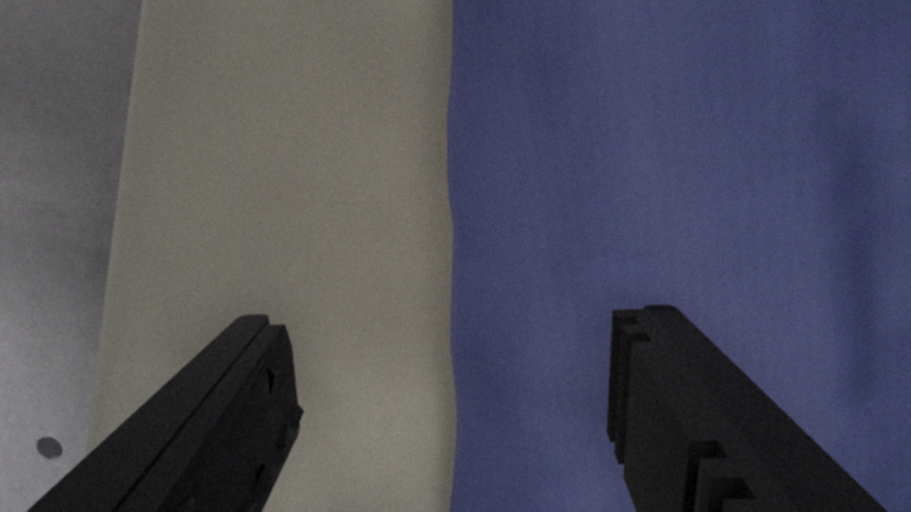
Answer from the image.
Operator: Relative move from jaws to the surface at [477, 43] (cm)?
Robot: right: 0.2 cm, up: 3.7 cm, forward: 0.5 cm
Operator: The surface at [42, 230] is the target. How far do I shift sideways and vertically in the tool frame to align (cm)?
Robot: left: 17.8 cm, down: 3.0 cm
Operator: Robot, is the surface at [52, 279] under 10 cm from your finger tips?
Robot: no
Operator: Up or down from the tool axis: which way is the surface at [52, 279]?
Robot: down
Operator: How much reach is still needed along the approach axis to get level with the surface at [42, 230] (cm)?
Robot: around 16.8 cm
